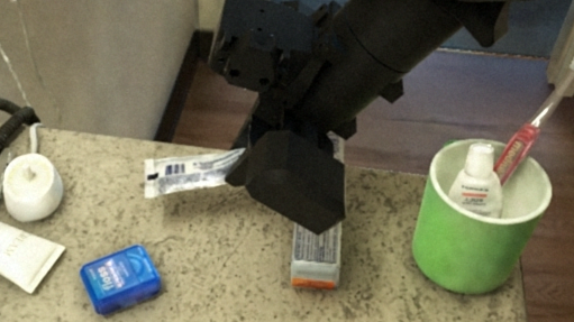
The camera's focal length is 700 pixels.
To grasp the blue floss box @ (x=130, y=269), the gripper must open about 5.2 cm.
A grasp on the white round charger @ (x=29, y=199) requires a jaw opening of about 4.8 cm.
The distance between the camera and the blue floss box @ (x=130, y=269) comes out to 50.8 cm.
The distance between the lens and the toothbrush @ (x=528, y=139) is 46.3 cm.
